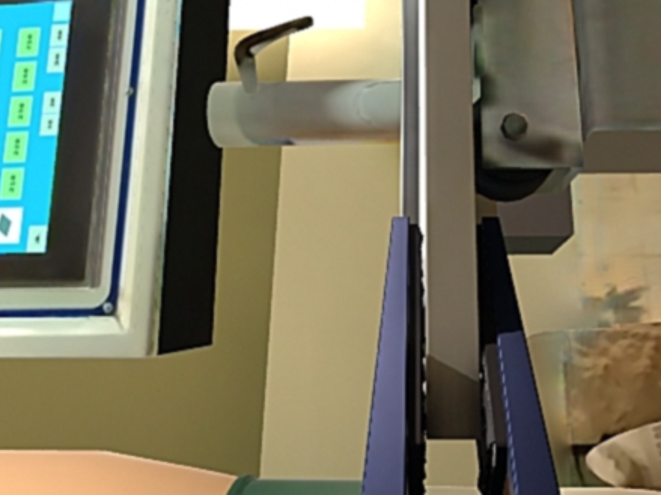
which one is more distant the white panel at (447, 3) or the spot at pixel (136, 149)
=> spot at pixel (136, 149)
Ranking the spot at pixel (175, 2) and the spot at pixel (651, 426) by distance from the camera, which comes out farther?
=> spot at pixel (651, 426)
How much greater is the camera distance to the spot at pixel (505, 45) than to the spot at pixel (526, 375)? (in centimeters) Just the number.
=> 5.6
Can you tell how far the spot at pixel (478, 62) is from the camera? (in centimeters) Just the number.
=> 16.5
How far off is the spot at pixel (131, 212) from whoever took this picture? (in centimeters) Just the number.
=> 56.9
Say how far the white panel at (447, 3) is from the spot at pixel (136, 149). (in centimeters) Just the number.
=> 48.5
What is the direct line distance between the spot at pixel (131, 212) and the spot at pixel (478, 62)? (in centimeters) Just the number.
=> 45.1
Not the pixel distance, the real one: how far is the spot at pixel (505, 45) from the spot at pixel (651, 426)? (in centimeters) Just the number.
=> 163.6
